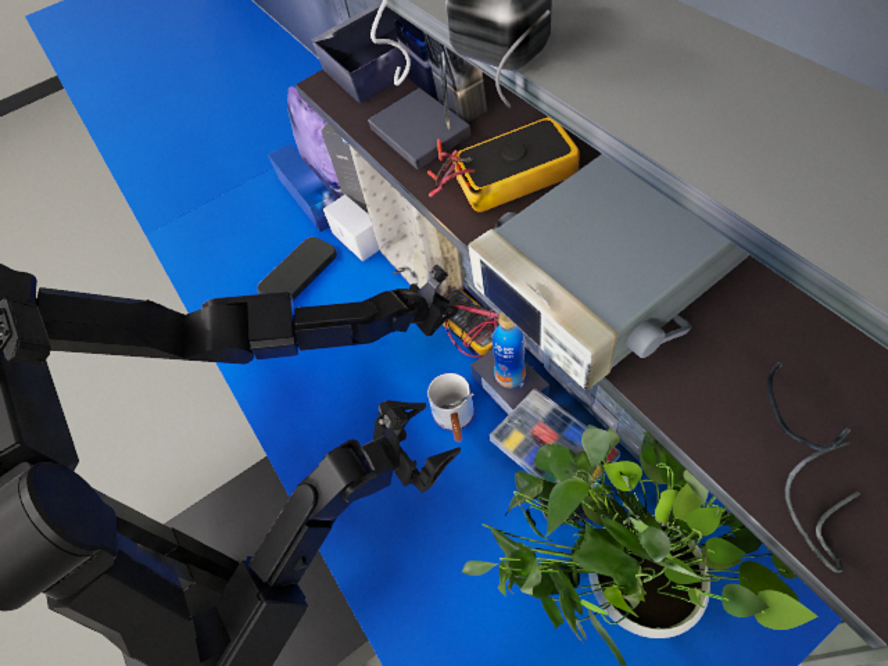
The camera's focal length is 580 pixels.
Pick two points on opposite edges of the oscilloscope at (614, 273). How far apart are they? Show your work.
Real span ≈ 23.6 cm
Edges: (537, 200), (681, 335)
Span in the image = √((681 - 537)² + (335 - 200)²) = 197 px
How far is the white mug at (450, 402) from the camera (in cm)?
112.6
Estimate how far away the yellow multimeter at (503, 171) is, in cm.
89.6
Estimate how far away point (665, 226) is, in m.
0.666
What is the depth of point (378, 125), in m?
0.965
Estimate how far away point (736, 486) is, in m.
0.598
